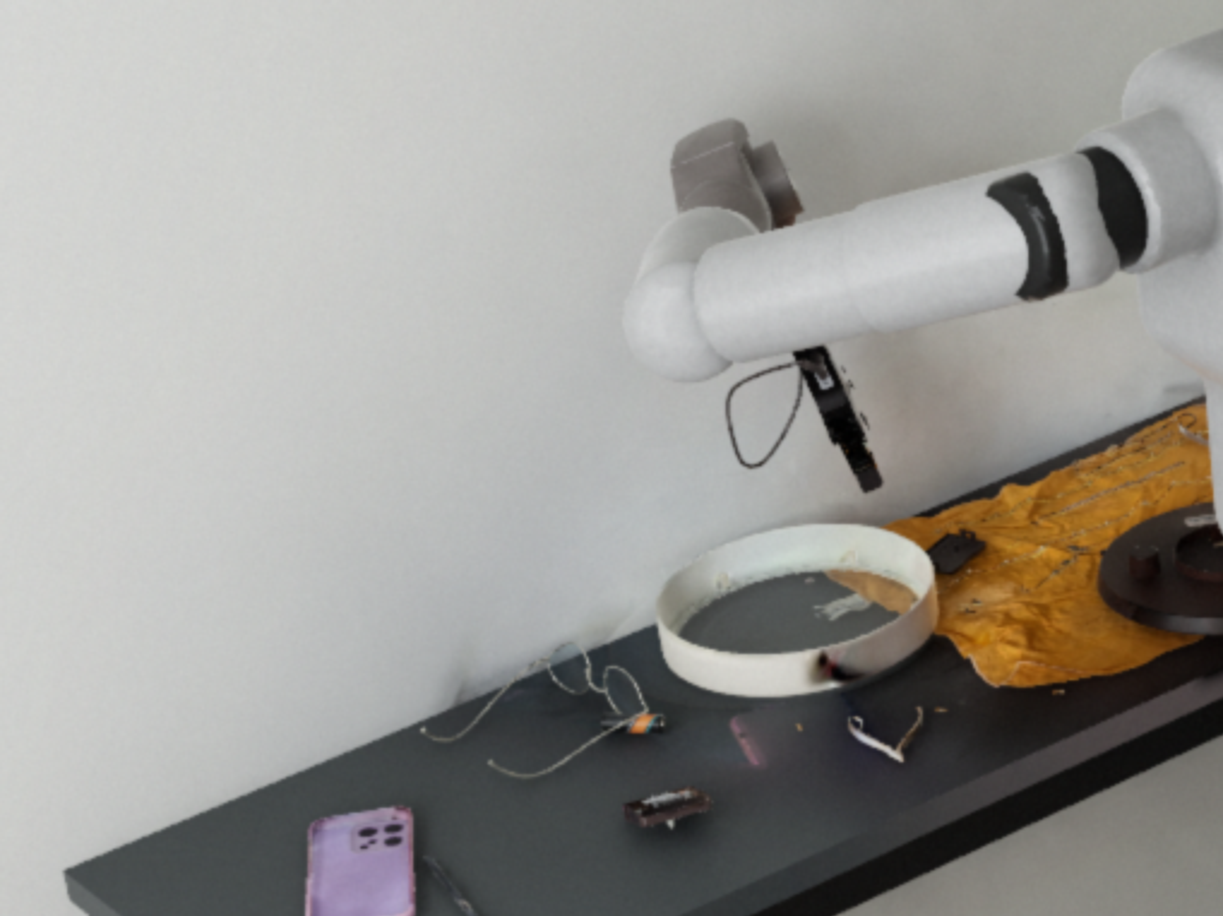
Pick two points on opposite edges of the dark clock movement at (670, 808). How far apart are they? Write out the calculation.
True span: about 6.4 cm
Edge pixels: (627, 820), (710, 798)
Span in pixels = sqrt((710 - 627)^2 + (820 - 798)^2) = 86 px
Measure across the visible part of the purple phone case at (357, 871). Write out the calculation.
True span: about 7.8 cm
Edge pixels: (307, 873), (412, 869)
Span in pixels = sqrt((412 - 307)^2 + (873 - 869)^2) = 105 px
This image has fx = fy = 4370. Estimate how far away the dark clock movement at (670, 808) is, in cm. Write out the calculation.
Distance = focal length * true span / span in pixels = 4370 * 6.4 / 86 = 325.2 cm
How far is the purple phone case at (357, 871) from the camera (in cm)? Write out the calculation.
Distance = focal length * true span / span in pixels = 4370 * 7.8 / 105 = 324.6 cm
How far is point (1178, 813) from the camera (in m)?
3.916
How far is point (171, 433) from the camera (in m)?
3.217
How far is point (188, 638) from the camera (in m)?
3.271
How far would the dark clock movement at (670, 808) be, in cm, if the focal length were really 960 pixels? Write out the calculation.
Distance = focal length * true span / span in pixels = 960 * 6.4 / 86 = 71.4 cm
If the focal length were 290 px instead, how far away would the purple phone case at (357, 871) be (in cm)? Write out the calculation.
Distance = focal length * true span / span in pixels = 290 * 7.8 / 105 = 21.5 cm
